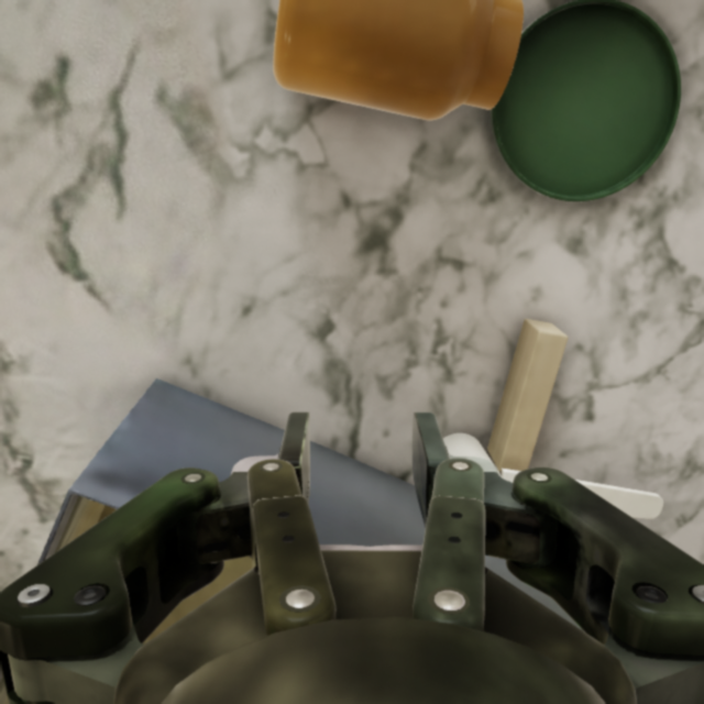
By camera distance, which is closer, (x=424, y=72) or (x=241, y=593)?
(x=241, y=593)

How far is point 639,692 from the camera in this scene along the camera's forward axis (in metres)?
0.110

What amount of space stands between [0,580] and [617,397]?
0.356 m

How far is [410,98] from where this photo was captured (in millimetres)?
253

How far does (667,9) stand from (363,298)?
0.620ft

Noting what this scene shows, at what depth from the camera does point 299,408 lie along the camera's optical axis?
34.7cm

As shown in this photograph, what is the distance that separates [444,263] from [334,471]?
11.7 centimetres

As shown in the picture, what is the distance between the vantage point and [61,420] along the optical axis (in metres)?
0.343

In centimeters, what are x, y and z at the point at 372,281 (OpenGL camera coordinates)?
(1.0, 3.5, -32.8)

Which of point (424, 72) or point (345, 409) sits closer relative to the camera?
point (424, 72)

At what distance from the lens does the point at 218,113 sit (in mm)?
301

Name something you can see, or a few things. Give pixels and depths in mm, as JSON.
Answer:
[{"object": "green round lid", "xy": [559, 109], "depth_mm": 305}, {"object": "wooden block", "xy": [514, 415], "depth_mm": 327}]

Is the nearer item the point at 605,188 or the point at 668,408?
the point at 605,188

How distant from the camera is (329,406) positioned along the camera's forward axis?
0.347 metres

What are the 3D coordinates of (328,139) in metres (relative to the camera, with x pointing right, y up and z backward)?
(-0.011, 0.099, -0.306)

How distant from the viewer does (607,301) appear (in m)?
0.336

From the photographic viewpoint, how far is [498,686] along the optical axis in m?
0.070

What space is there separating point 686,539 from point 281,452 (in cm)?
30.7
